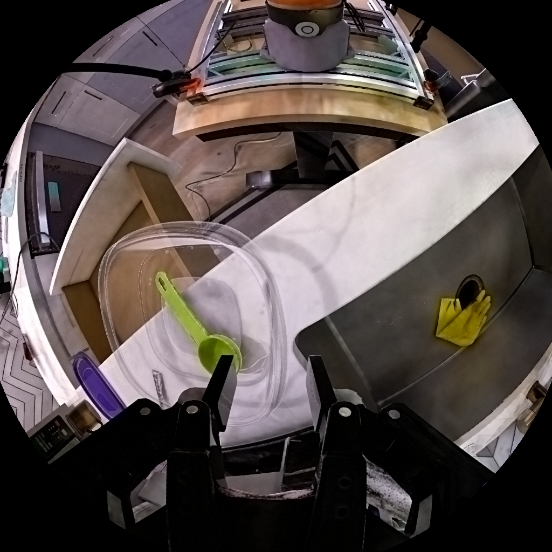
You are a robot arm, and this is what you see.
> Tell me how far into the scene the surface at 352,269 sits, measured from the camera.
Approximately 15 cm.
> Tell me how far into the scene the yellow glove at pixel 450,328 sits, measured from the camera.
Approximately 35 cm.
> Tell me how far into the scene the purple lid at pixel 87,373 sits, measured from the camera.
Approximately 25 cm.
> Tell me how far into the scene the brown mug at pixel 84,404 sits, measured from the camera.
Approximately 28 cm.
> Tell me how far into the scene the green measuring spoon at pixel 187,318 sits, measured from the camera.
Approximately 16 cm.
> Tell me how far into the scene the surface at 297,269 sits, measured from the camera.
Approximately 16 cm.
